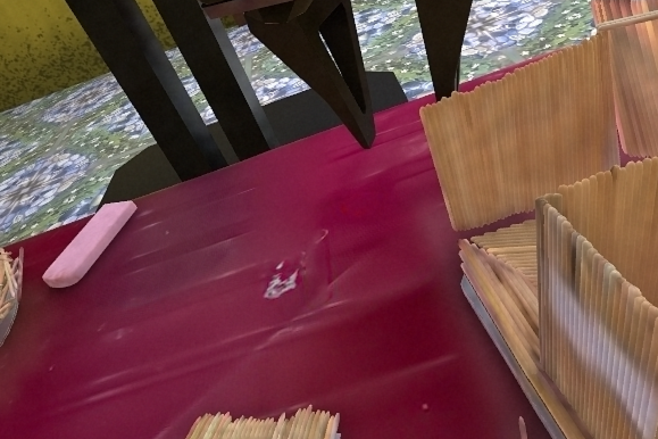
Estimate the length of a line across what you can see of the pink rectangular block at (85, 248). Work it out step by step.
Physical span ~ 6.6 cm
Endpoints: (52, 287), (127, 201)
Span in pixels = sqrt((127 - 52)**2 + (287 - 201)**2) = 114 px
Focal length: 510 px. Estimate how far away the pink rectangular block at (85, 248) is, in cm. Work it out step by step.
Distance from the camera = focal length * physical span / span in pixels = 510 * 6.6 / 114 = 29.5 cm
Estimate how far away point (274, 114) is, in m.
1.02
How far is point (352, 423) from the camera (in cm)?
16.8
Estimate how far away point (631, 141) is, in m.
0.21
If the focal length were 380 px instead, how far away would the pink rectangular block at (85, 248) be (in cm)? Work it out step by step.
Distance from the camera = focal length * physical span / span in pixels = 380 * 6.6 / 114 = 22.0 cm
